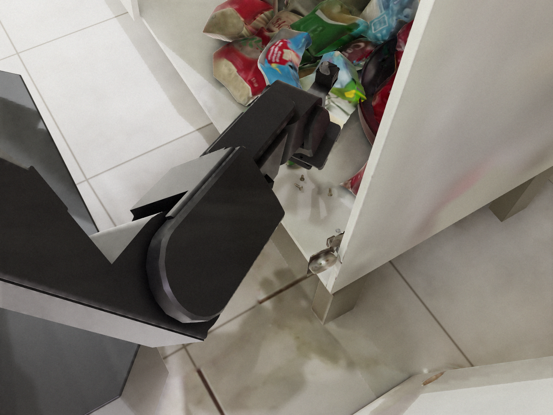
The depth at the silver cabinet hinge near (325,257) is 28.6 in.
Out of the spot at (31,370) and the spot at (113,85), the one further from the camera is the spot at (113,85).
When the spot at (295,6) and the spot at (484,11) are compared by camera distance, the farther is the spot at (295,6).
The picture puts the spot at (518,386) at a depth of 22.2 in.
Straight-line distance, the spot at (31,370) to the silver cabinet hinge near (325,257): 14.8 in.
